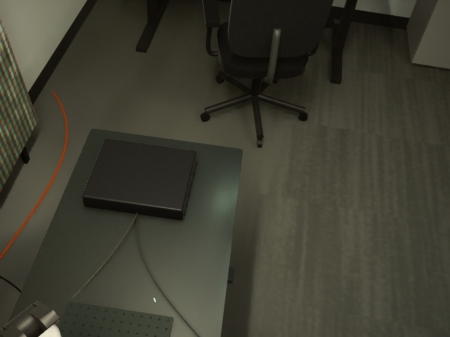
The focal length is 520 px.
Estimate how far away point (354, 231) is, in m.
2.64
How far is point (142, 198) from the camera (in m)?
1.68
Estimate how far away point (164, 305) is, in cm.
150.6
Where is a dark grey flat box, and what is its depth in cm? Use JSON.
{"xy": [147, 185], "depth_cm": 171.8}
